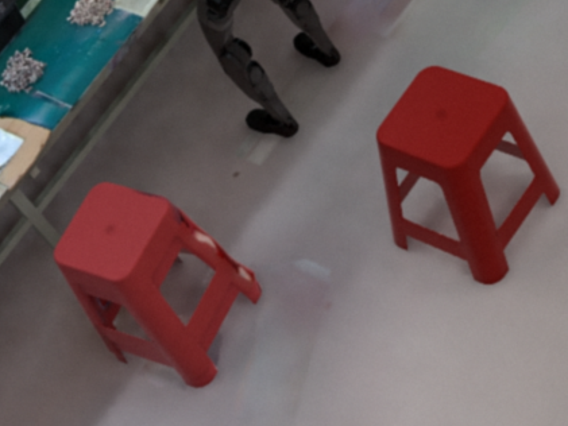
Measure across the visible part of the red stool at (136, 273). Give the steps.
Real size ≈ 50.4 cm
Edge pixels: (65, 230), (211, 318)
Size in the image = sqrt((211 - 65)^2 + (318 - 230)^2) = 170 px
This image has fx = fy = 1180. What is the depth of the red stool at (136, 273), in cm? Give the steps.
Depth = focal length * real size / size in the image = 1180 * 50.4 / 170 = 349.8 cm
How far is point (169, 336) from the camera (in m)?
3.376
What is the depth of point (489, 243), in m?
3.246
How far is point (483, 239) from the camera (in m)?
3.227
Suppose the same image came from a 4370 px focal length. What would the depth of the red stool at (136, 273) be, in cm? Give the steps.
Depth = focal length * real size / size in the image = 4370 * 50.4 / 170 = 1295.6 cm
